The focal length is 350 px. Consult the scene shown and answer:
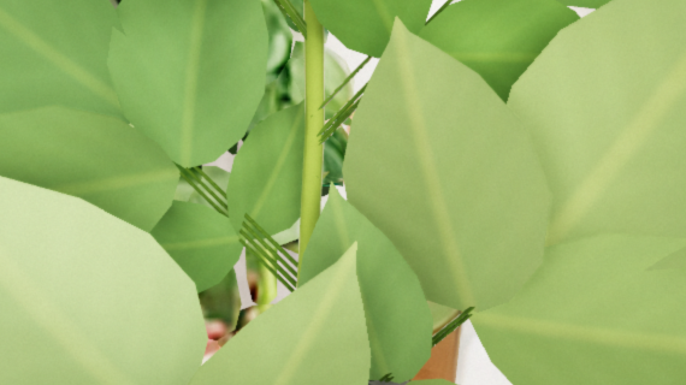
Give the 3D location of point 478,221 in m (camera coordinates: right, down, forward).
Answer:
(0.021, 0.004, 0.058)

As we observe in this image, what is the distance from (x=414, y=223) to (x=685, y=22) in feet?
0.165

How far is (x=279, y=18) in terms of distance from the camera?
24.6cm

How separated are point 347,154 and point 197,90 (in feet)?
0.099

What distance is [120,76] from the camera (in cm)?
5.7

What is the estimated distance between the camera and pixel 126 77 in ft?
0.188

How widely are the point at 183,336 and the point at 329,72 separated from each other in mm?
252

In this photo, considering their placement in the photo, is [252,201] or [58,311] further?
[252,201]

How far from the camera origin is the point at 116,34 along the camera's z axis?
5.5cm

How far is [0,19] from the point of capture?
0.055 m

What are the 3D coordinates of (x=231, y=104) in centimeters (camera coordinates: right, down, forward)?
(-2.0, -1.6, 6.0)

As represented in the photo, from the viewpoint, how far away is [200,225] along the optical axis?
6.7 centimetres

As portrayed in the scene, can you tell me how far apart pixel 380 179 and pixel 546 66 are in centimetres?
3.2

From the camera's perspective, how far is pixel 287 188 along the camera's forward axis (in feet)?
0.242

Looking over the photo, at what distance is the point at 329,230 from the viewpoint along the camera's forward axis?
0.065 m

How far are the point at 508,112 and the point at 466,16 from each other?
1.00 inches

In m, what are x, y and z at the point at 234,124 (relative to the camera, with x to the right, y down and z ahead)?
(-0.020, -0.012, 0.061)

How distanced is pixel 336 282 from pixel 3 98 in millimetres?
70

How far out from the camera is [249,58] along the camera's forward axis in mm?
57
